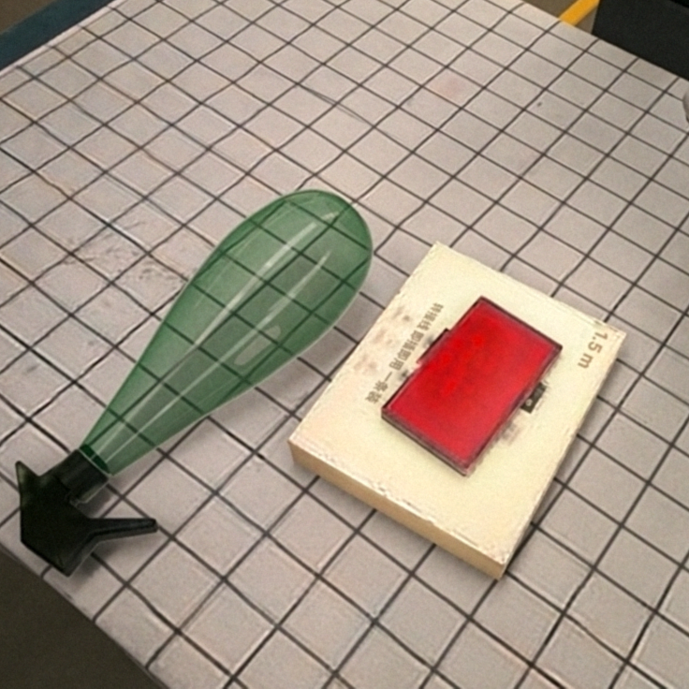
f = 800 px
Tip to tip, the green spray bottle at pixel (x=278, y=293) measures about 24.4cm.
The cardboard box at pixel (x=456, y=545) lies at roughly 51.9cm from the camera.
In this image, the depth of the green spray bottle at pixel (x=278, y=293) is roughly 53.5cm.
Width-wise, the green spray bottle at pixel (x=278, y=293) comes in at 8.4cm.
The z-distance from the camera to the red flat case is 56.1cm.
The width across the red flat case works out to 7.8cm.
The green spray bottle at pixel (x=278, y=293) and the cardboard box at pixel (x=456, y=545) sit about 20.4cm from each other.
